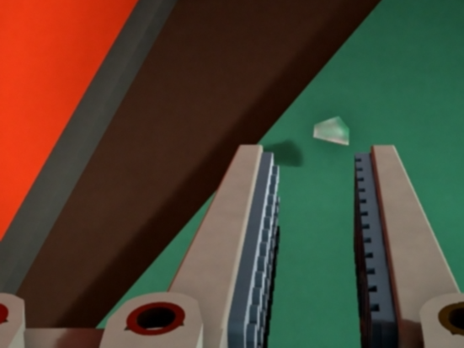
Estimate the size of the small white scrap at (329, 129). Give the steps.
Actual size ~ 1.0 cm
Edge pixels: (314, 129), (348, 131)
Size in the image = sqrt((348 - 314)**2 + (131 - 129)**2) = 34 px
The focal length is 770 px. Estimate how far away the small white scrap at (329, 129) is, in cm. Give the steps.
Depth = focal length * actual size / size in the image = 770 * 1.0 / 34 = 22.6 cm
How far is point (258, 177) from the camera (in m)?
0.129
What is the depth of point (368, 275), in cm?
9.9
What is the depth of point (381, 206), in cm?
11.7
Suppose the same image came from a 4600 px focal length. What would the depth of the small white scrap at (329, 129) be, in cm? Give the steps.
Depth = focal length * actual size / size in the image = 4600 * 1.0 / 34 = 135.3 cm
